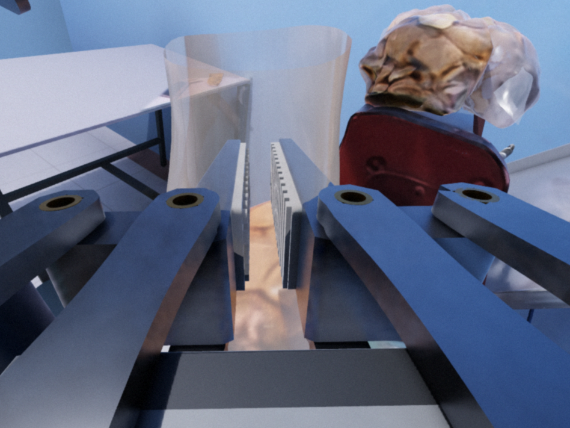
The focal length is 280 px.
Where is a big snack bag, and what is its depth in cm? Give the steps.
Position in the image: (439, 83)
Opposite edges: (366, 53), (485, 69)
Span in the image = sqrt((485 - 366)^2 + (69 - 53)^2) = 120 px
Real span ≈ 13.5 cm
Distance = focal length * real span / span in the image = 280 * 13.5 / 120 = 31.5 cm
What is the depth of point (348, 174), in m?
0.403
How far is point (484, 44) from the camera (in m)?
0.290
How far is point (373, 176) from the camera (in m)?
0.385
